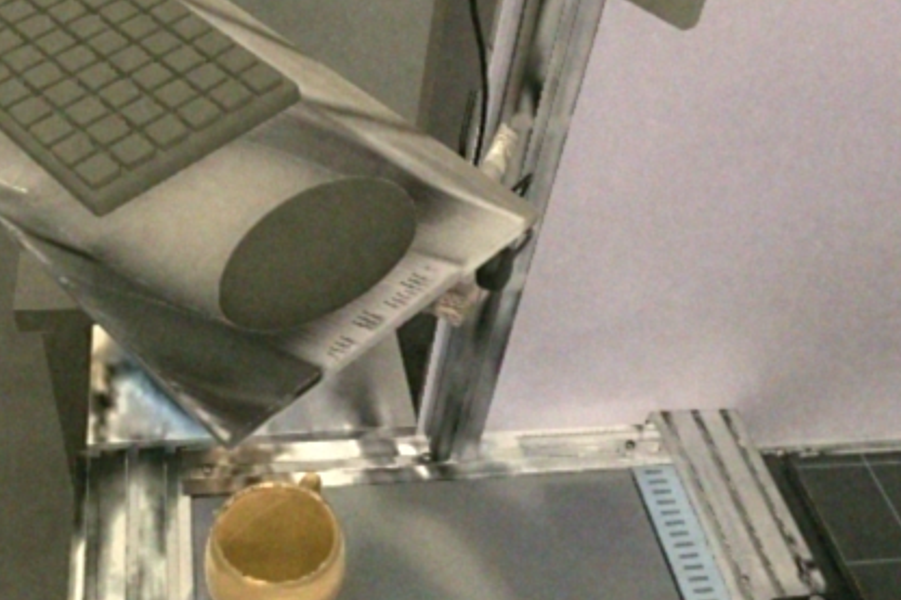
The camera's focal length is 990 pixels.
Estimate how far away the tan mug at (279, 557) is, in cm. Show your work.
Actual span ≈ 9.8 cm
Edges: (205, 574), (344, 543)
Apparent span = sqrt((344 - 205)^2 + (574 - 543)^2) = 142 px
Depth = focal length * actual span / apparent span = 990 * 9.8 / 142 = 68.3 cm
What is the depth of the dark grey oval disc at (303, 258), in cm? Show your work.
Actual span ≈ 9.6 cm
Edges: (219, 301), (413, 204)
Apparent span = sqrt((413 - 219)^2 + (301 - 204)^2) = 217 px
Depth = focal length * actual span / apparent span = 990 * 9.6 / 217 = 43.8 cm
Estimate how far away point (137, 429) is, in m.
0.83
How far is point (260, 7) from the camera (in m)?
1.33
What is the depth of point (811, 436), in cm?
99.0
